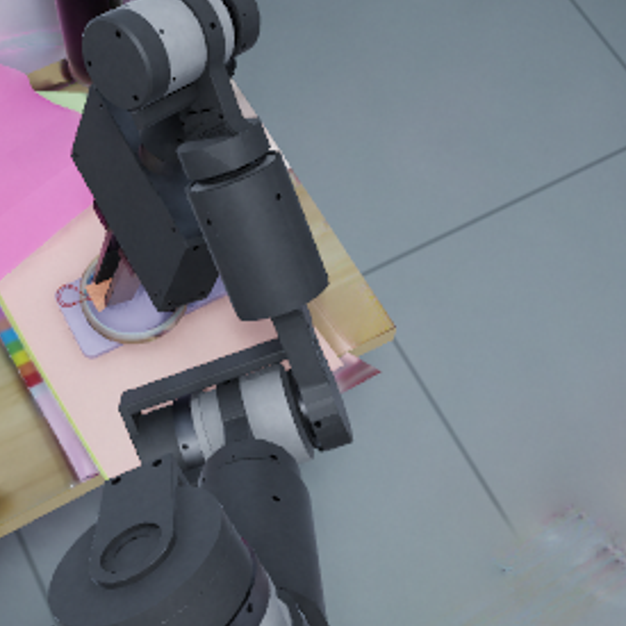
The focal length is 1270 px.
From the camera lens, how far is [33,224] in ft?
3.60

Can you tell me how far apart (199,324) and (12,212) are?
0.637 feet

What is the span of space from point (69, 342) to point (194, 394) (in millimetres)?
229

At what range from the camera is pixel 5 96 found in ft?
3.84

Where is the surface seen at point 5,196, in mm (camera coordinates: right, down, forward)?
(-269, -102, 1109)

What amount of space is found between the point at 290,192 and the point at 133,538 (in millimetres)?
307

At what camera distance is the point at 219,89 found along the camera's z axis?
77.7 cm

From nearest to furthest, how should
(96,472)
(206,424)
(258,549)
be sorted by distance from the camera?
(258,549) < (206,424) < (96,472)

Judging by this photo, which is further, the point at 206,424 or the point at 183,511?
the point at 206,424

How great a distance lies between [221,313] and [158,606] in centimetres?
56.8

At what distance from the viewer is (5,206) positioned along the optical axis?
1104 mm

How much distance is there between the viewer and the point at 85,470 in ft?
3.35

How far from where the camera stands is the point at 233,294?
2.695 ft

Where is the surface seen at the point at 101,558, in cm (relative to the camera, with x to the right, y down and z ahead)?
(-9.1, 10.6, 55.6)

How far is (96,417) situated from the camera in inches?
40.58

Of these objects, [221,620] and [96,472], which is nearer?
[221,620]

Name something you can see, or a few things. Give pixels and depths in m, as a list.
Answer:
- white ring (87, 276): 1.065 m

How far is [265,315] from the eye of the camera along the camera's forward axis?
2.672 ft
